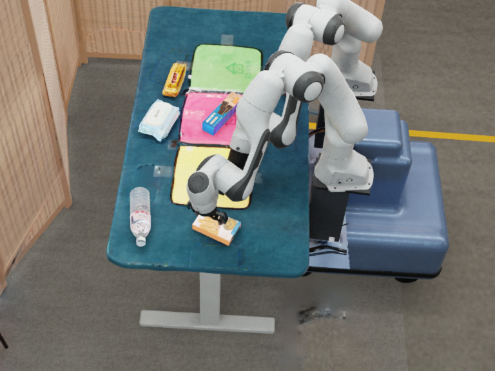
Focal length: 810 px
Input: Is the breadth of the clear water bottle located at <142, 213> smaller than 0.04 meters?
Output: nope
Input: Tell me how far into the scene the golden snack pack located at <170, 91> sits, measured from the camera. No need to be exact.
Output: 3.3 meters
